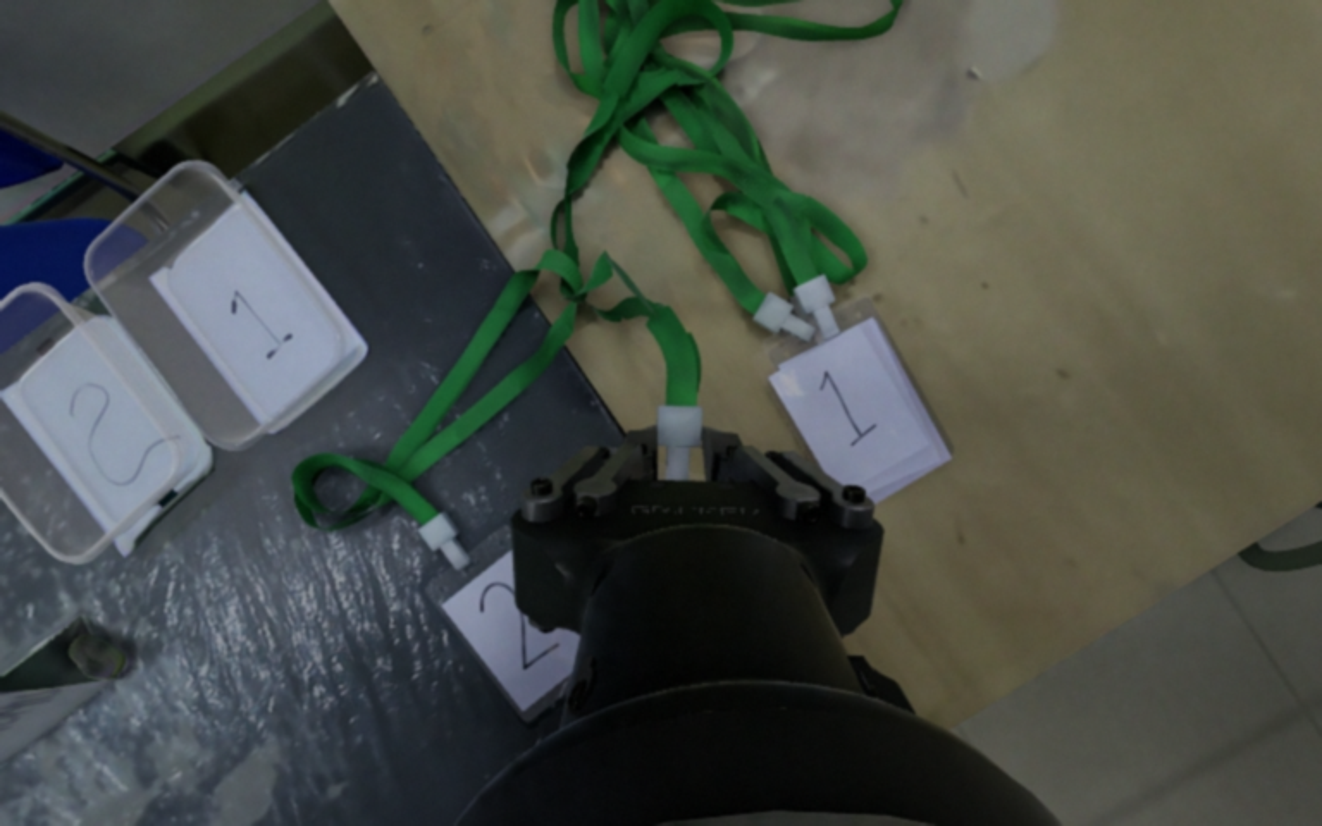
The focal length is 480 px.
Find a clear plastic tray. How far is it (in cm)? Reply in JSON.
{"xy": [226, 317], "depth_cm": 34.9}
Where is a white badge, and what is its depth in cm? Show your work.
Position in the image: (864, 410)
Endpoints: (784, 299), (892, 483)
Apparent size = sqrt((892 - 784)**2 + (483 - 299)**2) = 213 px
Real size ~ 14.0 cm
Depth = focal length * real size / apparent size = 480 * 14.0 / 213 = 31.5 cm
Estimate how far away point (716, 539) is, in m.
0.088
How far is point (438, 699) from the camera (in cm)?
34.4
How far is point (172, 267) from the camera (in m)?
0.351
